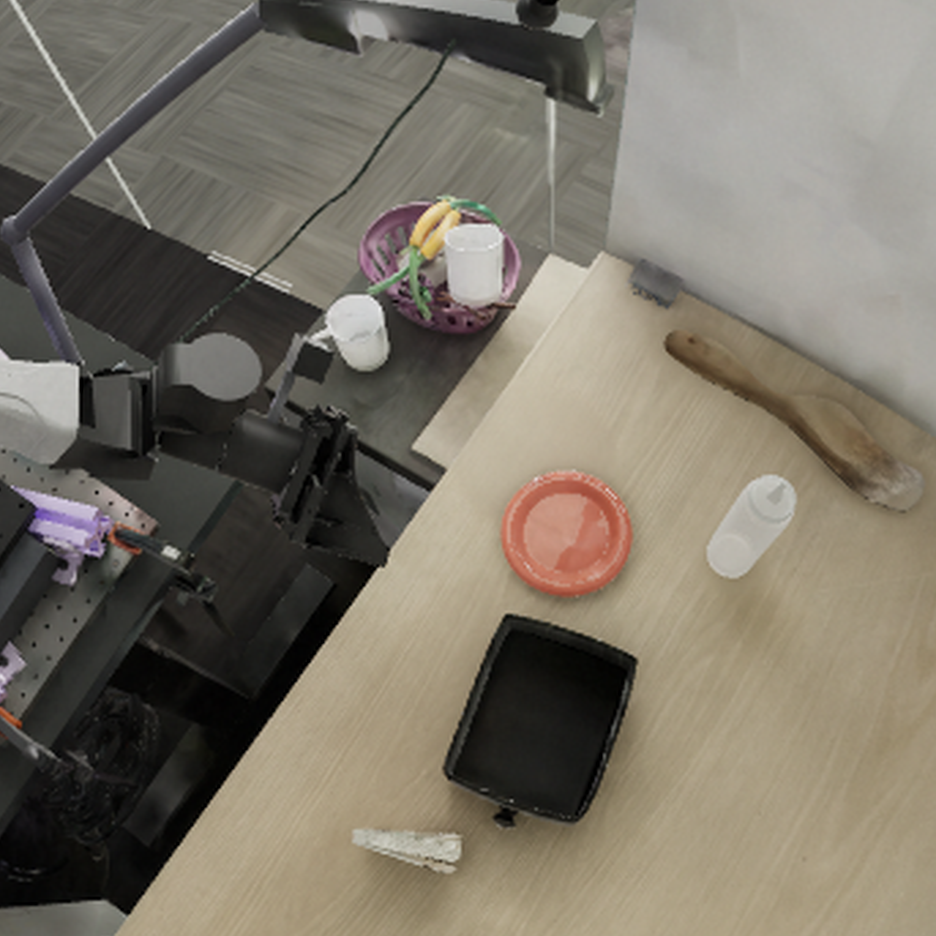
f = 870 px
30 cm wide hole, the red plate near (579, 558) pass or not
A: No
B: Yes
B
